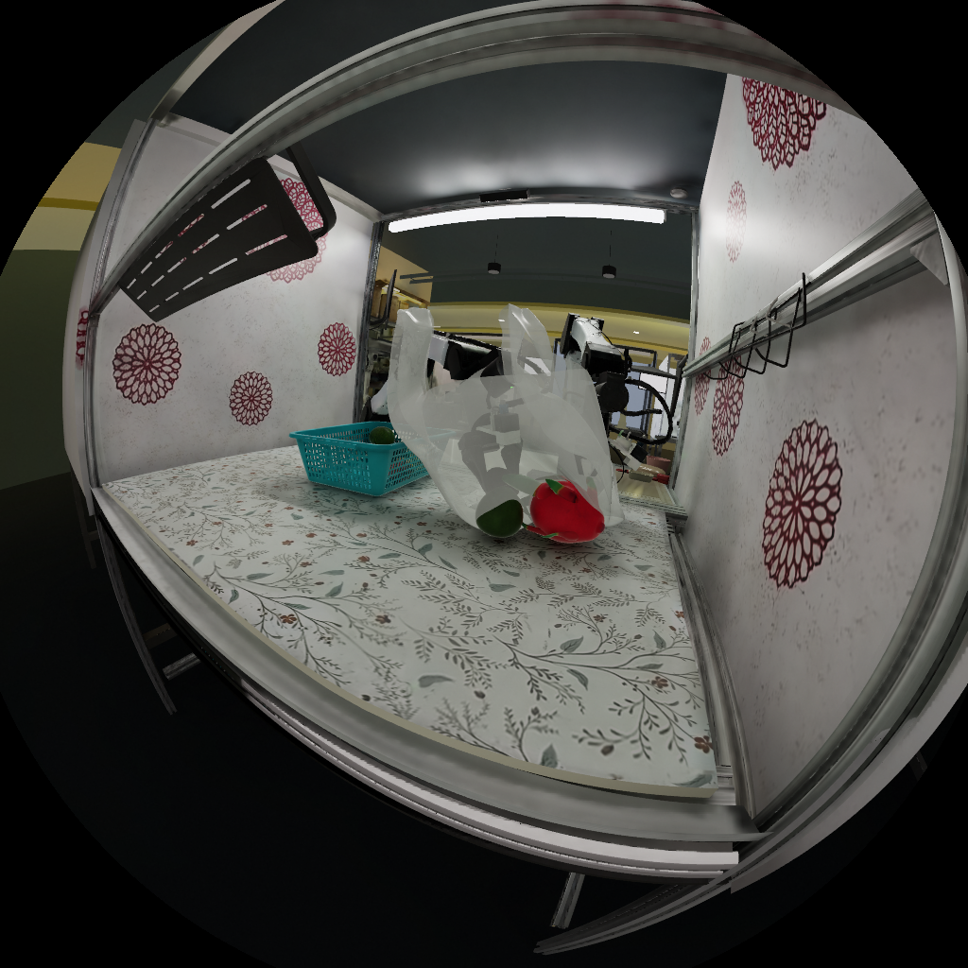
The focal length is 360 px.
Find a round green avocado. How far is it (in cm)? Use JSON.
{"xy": [511, 517], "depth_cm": 51.8}
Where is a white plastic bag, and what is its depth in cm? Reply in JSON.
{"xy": [496, 423], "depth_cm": 43.5}
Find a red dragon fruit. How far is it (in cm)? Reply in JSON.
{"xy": [580, 522], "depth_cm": 49.8}
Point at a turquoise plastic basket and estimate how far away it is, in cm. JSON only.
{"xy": [374, 484], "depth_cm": 65.6}
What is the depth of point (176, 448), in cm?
73.7
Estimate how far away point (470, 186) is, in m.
0.980
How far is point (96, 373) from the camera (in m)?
0.469
